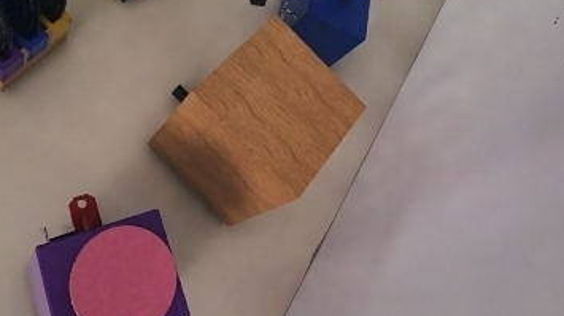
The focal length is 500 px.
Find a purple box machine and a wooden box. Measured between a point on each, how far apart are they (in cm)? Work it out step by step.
Purple box machine: pixel (96, 305), depth ≈ 38.4 cm
Wooden box: pixel (245, 121), depth ≈ 52.0 cm
Difference across the image ≈ 17.5 cm
Depth difference = 52.0 − 38.4 = 13.6 cm
Distance = √(difference across the image² + depth difference²) = √(17.5² + 13.6²) = 22.2 cm
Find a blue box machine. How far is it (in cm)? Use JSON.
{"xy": [340, 0], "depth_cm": 74.4}
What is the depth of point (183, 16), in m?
0.763
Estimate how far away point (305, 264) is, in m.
0.692
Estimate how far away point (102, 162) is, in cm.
63.1
